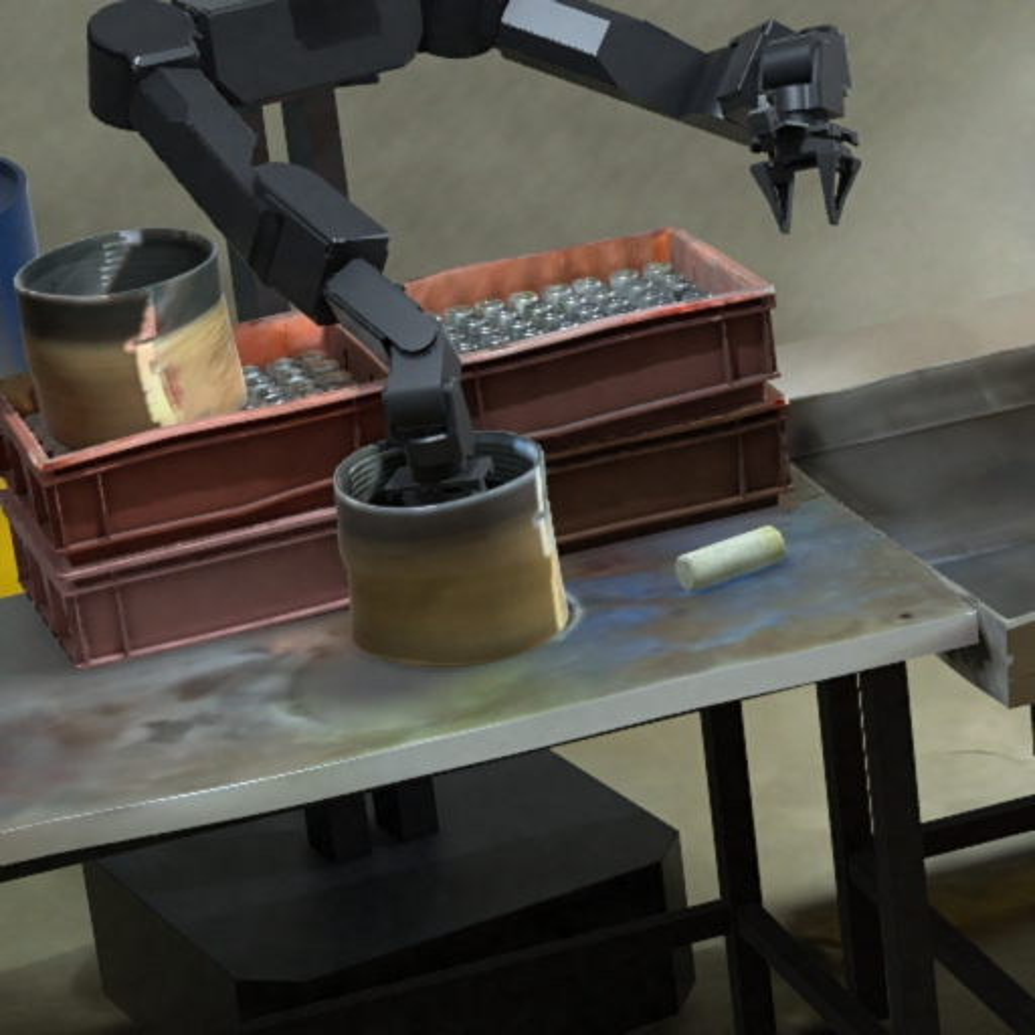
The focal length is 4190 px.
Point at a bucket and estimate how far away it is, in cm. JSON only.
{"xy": [496, 567], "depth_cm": 424.9}
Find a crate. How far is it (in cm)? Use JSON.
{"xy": [617, 488], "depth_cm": 453.6}
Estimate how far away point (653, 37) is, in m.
4.794
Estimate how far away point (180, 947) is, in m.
5.057
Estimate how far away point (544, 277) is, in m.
4.733
